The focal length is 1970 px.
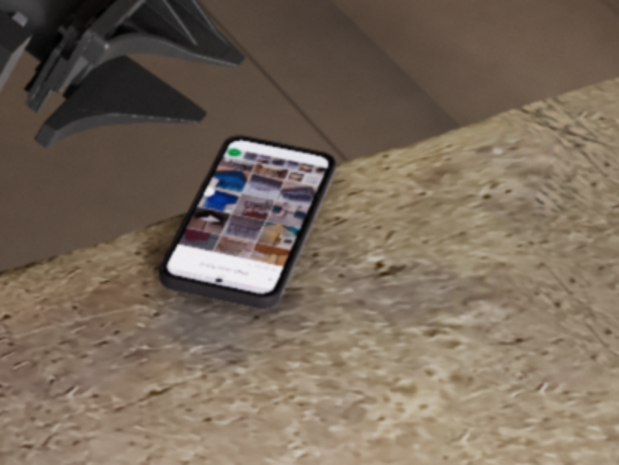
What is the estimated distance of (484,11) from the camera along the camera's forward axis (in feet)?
10.449

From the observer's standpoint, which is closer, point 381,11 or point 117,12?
point 117,12

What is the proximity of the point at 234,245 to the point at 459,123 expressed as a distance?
169.7 cm

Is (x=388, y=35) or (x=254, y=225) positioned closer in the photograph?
(x=254, y=225)

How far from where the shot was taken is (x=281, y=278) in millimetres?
1237

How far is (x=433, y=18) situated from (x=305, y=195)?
6.194 feet

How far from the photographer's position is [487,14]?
317.8 cm

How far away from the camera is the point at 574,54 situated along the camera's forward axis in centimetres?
309.9

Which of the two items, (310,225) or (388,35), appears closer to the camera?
(310,225)

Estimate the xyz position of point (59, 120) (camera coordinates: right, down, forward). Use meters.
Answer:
(-0.164, -0.073, 1.291)

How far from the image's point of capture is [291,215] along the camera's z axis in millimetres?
1289

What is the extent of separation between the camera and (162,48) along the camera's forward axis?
4.172 ft

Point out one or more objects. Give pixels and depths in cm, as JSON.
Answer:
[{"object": "black smartphone", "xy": [240, 200], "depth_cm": 129.8}]

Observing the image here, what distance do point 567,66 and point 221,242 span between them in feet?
6.181

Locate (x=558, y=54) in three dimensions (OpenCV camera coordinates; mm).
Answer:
(391, -279, 3095)

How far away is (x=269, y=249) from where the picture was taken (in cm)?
125.9

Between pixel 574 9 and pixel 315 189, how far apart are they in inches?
77.58

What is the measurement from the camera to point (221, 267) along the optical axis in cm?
124.1
